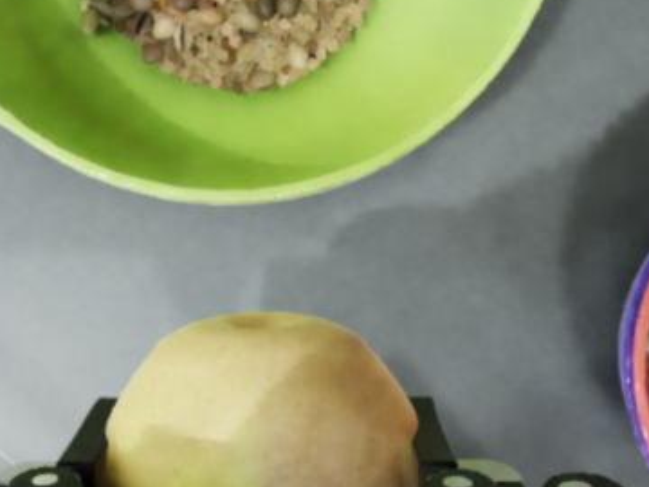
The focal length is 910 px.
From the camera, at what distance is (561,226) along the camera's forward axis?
1.110 ft

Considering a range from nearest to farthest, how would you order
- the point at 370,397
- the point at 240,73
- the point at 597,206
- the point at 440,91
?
the point at 370,397 → the point at 440,91 → the point at 240,73 → the point at 597,206

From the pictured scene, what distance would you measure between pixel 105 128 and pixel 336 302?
0.103 meters

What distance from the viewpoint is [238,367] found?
0.546 feet

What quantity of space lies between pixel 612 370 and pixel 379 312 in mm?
89

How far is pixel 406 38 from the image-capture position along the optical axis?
12.32 inches

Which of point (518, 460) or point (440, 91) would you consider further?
point (518, 460)

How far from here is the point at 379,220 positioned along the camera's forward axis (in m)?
0.334

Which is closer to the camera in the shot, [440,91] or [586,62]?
[440,91]

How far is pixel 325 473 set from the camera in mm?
160

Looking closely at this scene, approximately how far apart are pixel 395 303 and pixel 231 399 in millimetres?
176

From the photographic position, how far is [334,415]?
0.165m

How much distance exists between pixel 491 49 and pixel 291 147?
0.074 metres

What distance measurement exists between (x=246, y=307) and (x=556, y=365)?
116 mm

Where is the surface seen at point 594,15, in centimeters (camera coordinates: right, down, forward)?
(10.1, -8.5, 34.0)

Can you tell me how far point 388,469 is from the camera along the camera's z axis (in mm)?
167

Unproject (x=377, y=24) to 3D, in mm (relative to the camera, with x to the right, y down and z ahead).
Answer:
(19, -78, 321)

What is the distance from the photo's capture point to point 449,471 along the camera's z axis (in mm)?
162

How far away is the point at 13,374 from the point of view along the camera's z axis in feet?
1.065

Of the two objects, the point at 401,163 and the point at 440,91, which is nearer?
the point at 440,91

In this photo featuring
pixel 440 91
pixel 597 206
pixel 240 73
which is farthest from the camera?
pixel 597 206

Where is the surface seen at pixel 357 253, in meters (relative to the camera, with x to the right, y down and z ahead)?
(0.012, 0.004, 0.333)

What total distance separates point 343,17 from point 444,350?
126 mm
